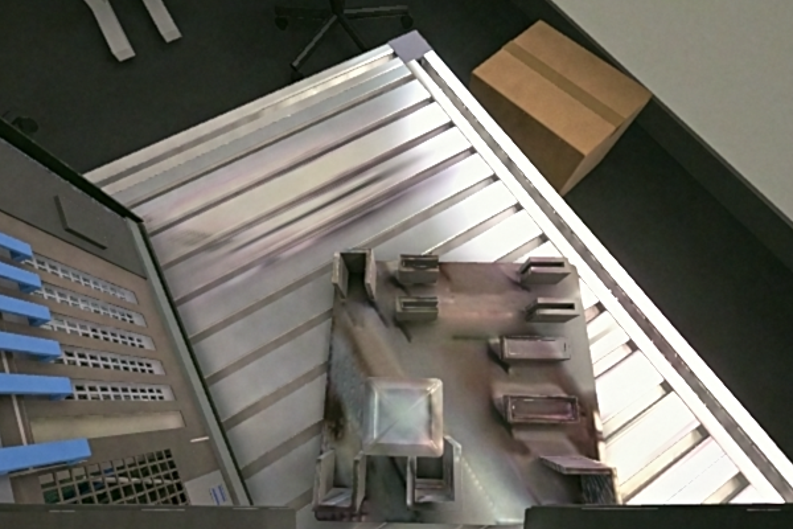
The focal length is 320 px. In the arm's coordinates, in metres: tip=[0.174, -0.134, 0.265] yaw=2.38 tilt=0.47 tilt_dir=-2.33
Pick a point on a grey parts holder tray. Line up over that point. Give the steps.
Grey parts holder tray: pixel (471, 373)
Spot straight below the gripper: (406, 437)
Error right in the image ≈ 0.053 m
Error up in the image ≈ 0.049 m
Image right, in the arm's axes = (cos(yaw), sin(yaw)) = (cos(2.38), sin(2.38)) = (-0.724, 0.690)
Image up, in the arm's axes = (-sin(yaw), cos(yaw)) = (-0.690, -0.724)
Move = error right × image right + error up × image up = 0.053 × (-0.724, 0.690) + 0.049 × (-0.690, -0.724) = (-0.072, 0.001) m
Goal = tip + move = (0.174, -0.134) + (-0.072, 0.001) = (0.102, -0.133) m
Length of the move = √((-0.072)² + 0.001²) = 0.072 m
Lined up already (within 0.02 m)? 0.072 ≥ 0.02, so no
